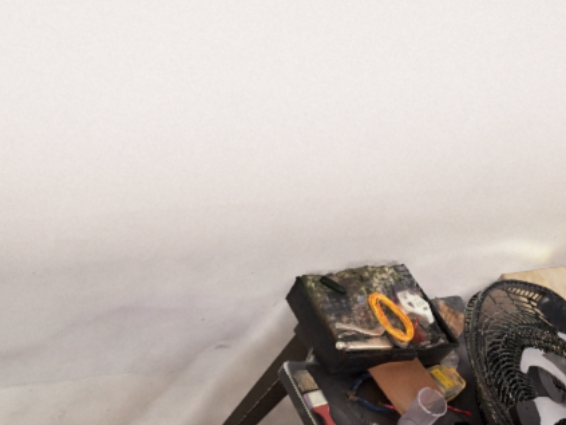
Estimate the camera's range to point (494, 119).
8.0 ft

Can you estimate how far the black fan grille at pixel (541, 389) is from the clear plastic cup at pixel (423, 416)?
1.1 ft

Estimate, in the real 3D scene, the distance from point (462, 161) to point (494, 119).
0.4 ft

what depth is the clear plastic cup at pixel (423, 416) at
7.9 ft

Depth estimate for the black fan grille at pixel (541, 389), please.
8.5 ft

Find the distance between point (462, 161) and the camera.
8.2 ft

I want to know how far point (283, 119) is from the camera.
6.9 ft

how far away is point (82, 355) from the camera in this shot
7.9 ft

